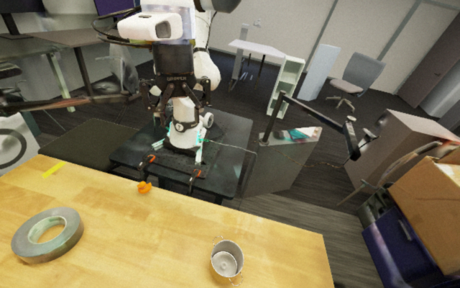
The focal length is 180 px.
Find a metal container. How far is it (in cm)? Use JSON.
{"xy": [223, 264], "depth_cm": 55.5}
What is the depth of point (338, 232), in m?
1.571
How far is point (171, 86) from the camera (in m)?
0.359
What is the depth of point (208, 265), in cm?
54.8
